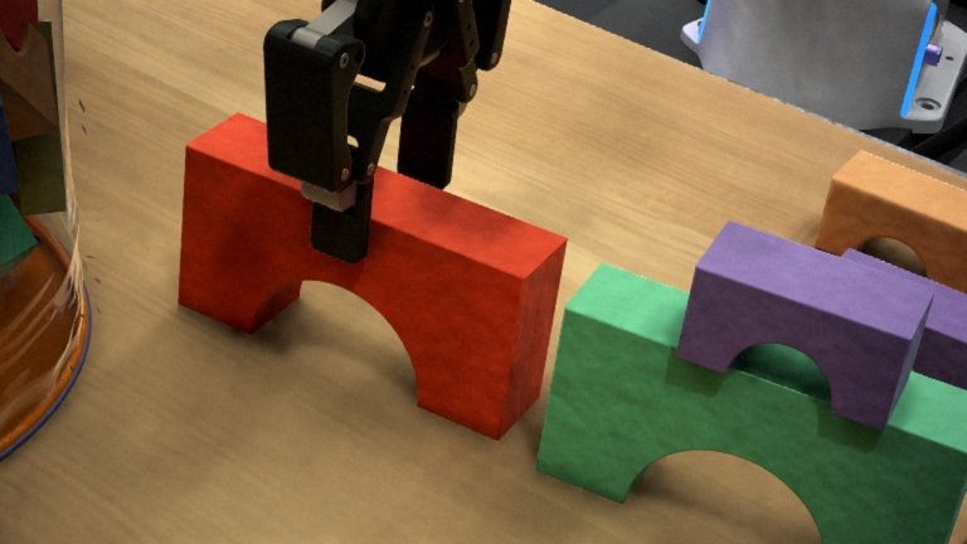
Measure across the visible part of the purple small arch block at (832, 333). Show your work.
True size ~ 7.7 cm
Opposite edges: (691, 287), (914, 361)
Size in the image = sqrt((914 - 691)**2 + (361 - 287)**2) = 235 px
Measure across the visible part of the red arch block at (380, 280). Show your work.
True size ~ 15.4 cm
Opposite edges: (182, 205), (548, 345)
Size in the image = sqrt((548 - 182)**2 + (345 - 205)**2) = 392 px
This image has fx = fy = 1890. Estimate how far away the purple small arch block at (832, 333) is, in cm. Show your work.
Distance = focal length * true size / size in the image = 1890 * 7.7 / 235 = 61.9 cm
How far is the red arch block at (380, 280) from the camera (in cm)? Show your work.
Distance = focal length * true size / size in the image = 1890 * 15.4 / 392 = 74.2 cm
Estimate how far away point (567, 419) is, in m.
0.69
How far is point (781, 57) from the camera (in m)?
1.19
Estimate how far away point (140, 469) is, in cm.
67.8
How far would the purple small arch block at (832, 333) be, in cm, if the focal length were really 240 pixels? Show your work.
Distance = focal length * true size / size in the image = 240 * 7.7 / 235 = 7.9 cm
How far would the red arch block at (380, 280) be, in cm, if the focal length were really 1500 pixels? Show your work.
Distance = focal length * true size / size in the image = 1500 * 15.4 / 392 = 58.9 cm
